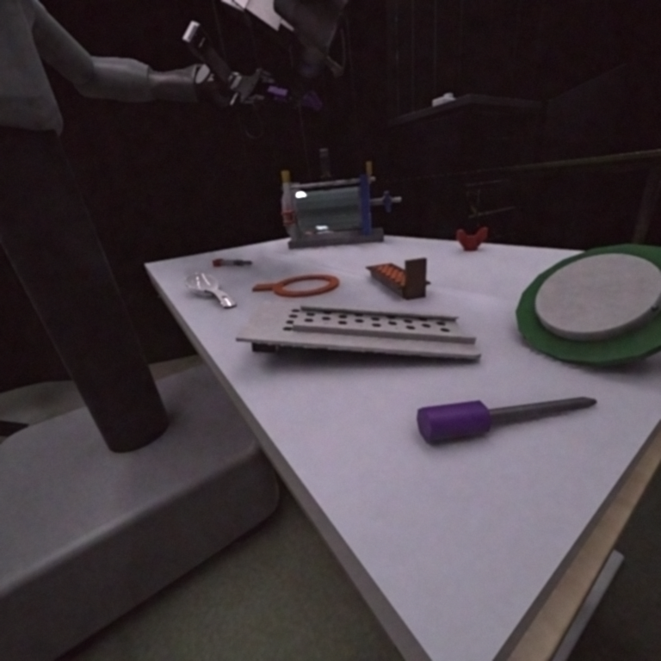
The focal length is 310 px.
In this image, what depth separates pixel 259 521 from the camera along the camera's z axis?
0.70m

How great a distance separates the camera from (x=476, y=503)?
0.12 m

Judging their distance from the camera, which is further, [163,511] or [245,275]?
[163,511]

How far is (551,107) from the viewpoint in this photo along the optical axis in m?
1.52

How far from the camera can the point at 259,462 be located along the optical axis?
65.6 centimetres

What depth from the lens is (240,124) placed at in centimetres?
148.8

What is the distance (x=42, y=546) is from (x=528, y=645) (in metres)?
0.70

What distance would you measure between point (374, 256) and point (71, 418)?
859 millimetres

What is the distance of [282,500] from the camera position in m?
0.81

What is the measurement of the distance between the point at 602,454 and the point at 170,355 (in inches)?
70.40

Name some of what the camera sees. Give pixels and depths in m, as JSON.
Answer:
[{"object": "brown tray", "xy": [416, 284], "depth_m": 0.325}, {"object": "glass cylinder", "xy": [324, 204], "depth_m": 0.664}, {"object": "base plate", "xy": [308, 243], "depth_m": 0.686}, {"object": "green disc", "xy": [616, 309], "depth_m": 0.182}, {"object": "purple-handled pin", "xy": [457, 425], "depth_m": 0.141}, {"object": "perforated tray", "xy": [302, 324], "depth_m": 0.219}]

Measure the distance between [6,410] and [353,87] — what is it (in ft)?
7.61

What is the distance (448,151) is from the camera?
4.607 ft

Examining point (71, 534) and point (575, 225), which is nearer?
point (71, 534)

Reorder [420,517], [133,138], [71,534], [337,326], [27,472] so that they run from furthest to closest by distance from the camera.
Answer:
1. [133,138]
2. [27,472]
3. [71,534]
4. [337,326]
5. [420,517]

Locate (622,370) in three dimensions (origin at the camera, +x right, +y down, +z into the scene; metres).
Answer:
(0.173, 0.024, 0.184)

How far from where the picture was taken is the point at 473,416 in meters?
0.14

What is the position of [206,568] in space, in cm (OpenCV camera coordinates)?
(-26.8, 51.7, 67.7)
